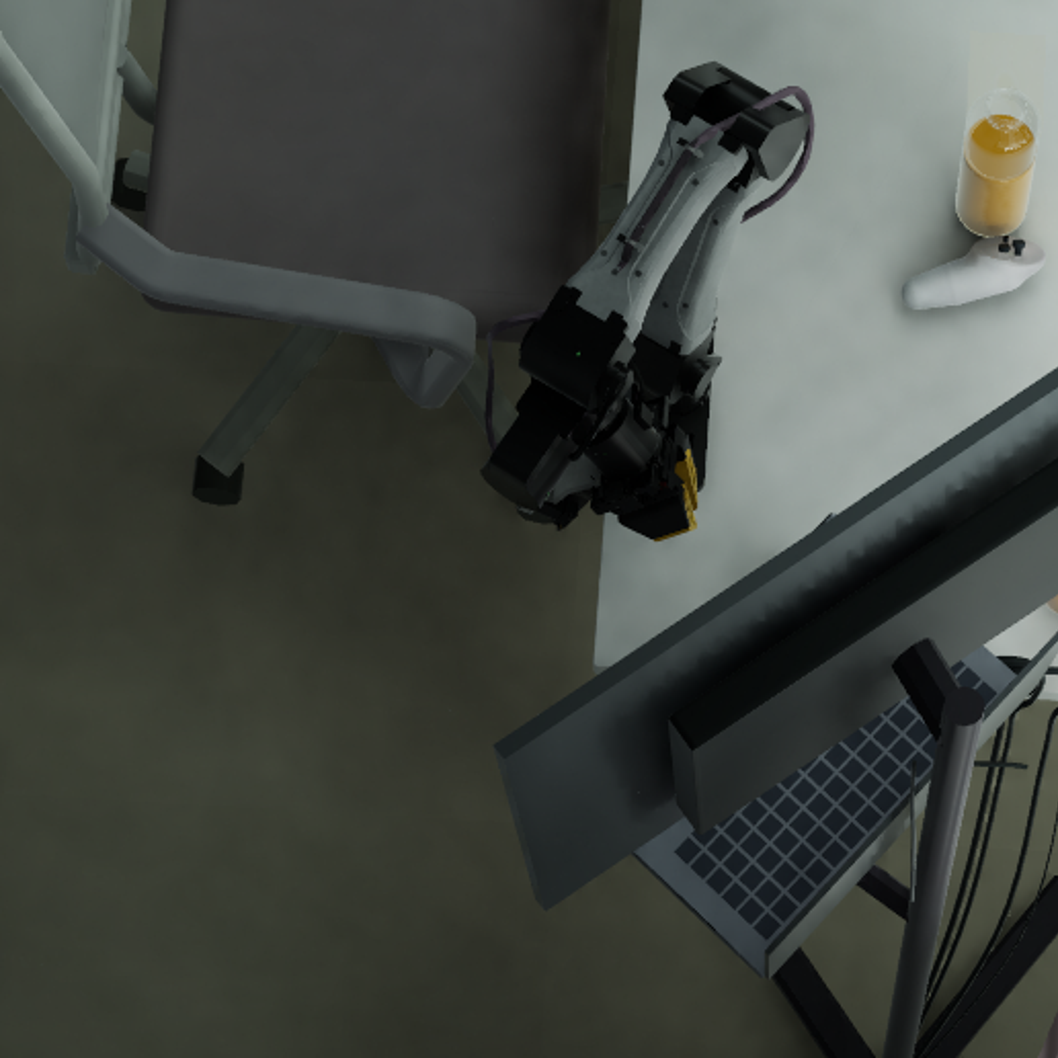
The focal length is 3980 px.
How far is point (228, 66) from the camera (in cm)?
394.2
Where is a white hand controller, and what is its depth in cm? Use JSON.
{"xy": [1015, 261], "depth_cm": 354.7}
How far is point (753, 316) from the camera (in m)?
3.58
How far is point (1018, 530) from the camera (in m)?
2.75
